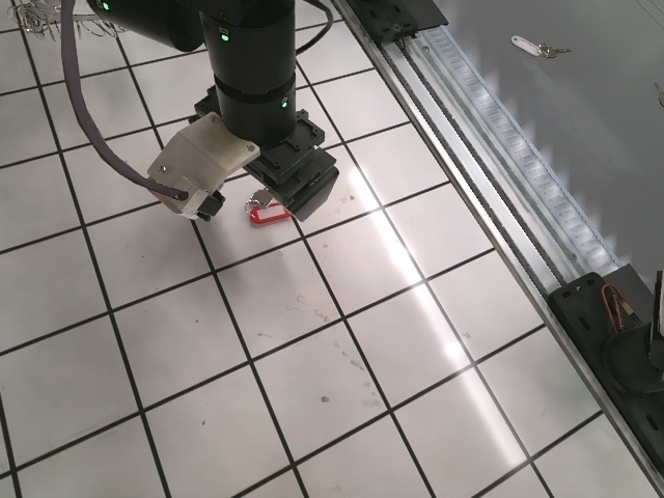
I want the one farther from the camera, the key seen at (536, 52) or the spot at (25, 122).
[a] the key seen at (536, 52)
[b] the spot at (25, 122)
[a]
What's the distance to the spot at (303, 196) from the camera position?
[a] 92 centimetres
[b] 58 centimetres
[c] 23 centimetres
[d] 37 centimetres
[d]
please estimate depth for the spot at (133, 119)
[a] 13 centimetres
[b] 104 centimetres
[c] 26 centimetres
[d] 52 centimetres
[d]
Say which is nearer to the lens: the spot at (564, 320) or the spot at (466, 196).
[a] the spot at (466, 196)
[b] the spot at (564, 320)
[b]
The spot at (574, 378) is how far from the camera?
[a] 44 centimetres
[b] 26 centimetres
[a]
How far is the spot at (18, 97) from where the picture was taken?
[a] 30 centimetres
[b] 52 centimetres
[b]
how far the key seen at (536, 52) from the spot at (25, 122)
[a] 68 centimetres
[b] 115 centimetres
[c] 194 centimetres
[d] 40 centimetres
[a]
